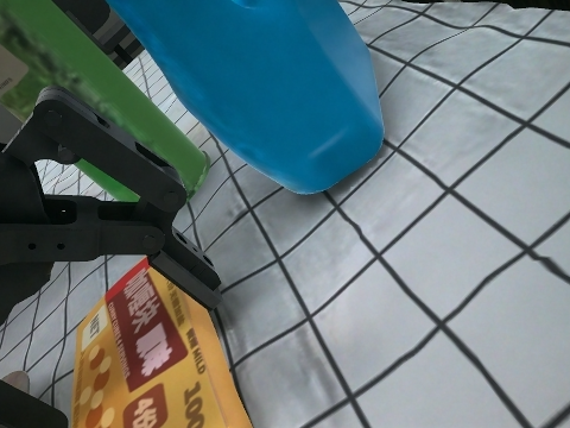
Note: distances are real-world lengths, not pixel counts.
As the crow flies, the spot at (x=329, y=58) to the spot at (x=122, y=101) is 15.7 centimetres.
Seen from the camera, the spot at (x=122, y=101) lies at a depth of 33.2 centimetres.
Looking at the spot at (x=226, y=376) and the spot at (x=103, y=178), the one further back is the spot at (x=103, y=178).
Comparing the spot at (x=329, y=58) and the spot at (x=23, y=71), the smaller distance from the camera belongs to the spot at (x=329, y=58).
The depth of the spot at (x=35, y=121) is 17.4 centimetres.
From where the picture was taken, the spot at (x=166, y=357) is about 22.0 centimetres away.
